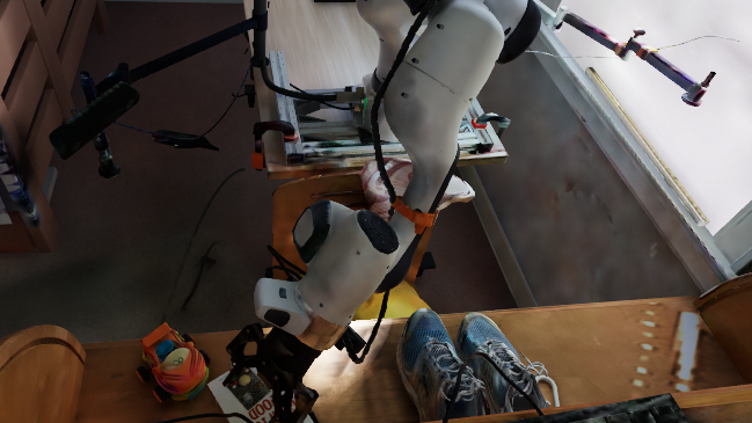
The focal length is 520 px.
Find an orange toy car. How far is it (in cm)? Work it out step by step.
Position in the image: (172, 349)
Edges: (147, 335), (197, 393)
Span in pixels = √((197 - 147)² + (393 - 335)²) = 77 px
Real span ≈ 12.5 cm
Distance from the camera = focal length × real span / span in pixels = 520 × 12.5 / 77 = 84.4 cm
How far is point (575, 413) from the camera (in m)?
0.462
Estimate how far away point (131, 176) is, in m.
2.133
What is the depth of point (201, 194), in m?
2.106
